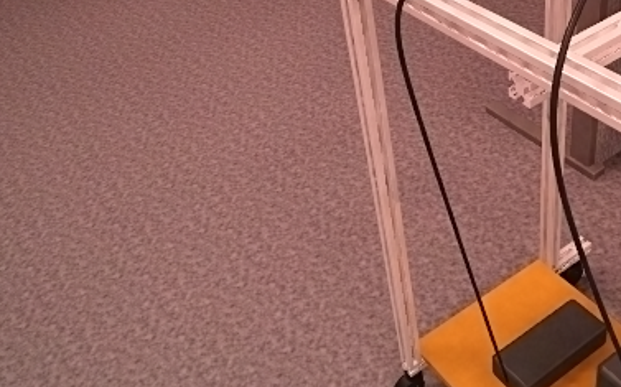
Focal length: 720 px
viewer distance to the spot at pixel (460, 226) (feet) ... 4.0
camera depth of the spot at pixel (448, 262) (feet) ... 3.8
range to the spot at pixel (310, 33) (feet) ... 5.8
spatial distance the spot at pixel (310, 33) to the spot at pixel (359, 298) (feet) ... 2.8
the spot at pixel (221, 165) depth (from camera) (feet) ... 4.7
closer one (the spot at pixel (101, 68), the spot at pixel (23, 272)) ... spot at pixel (23, 272)
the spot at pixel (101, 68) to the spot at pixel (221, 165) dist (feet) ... 1.9
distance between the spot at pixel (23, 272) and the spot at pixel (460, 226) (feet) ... 2.5
